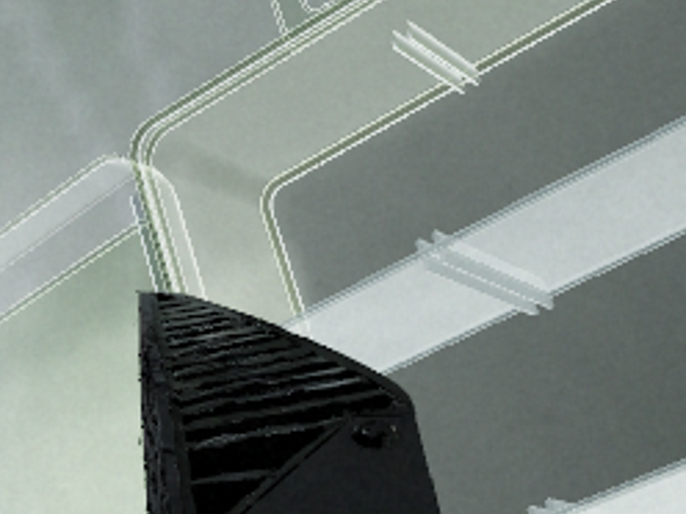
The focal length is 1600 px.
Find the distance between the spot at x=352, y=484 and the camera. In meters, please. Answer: 0.153m
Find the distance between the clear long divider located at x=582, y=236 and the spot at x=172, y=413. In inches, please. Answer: 6.0in
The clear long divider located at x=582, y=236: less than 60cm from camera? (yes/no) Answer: Yes
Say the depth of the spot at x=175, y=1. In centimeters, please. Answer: 39.4cm
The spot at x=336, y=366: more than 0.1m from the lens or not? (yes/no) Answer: Yes
